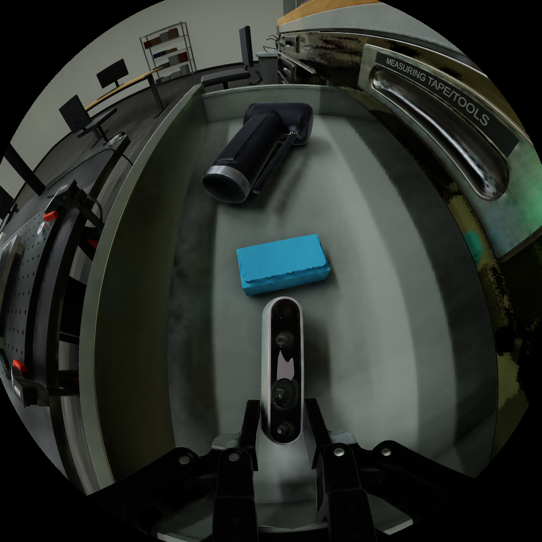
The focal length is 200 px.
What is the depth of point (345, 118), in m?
0.280
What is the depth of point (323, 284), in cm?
15.6
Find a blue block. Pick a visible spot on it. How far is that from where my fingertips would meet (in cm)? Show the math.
Where the fingertips would meet: at (282, 411), depth ~ 9.6 cm
Blue block: at (308, 259), depth ~ 13.9 cm
Ahead = object depth - fingertip depth = 13.9 - 9.6 = 4.3 cm
Right of the fingertips ~ 2.0 cm
Down from the fingertips ~ -8.9 cm
Straight-line distance = sqrt(ahead**2 + right**2 + down**2) = sqrt(4.3**2 + 2.0**2 + (-8.9)**2) = 10.1 cm
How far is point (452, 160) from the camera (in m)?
0.065
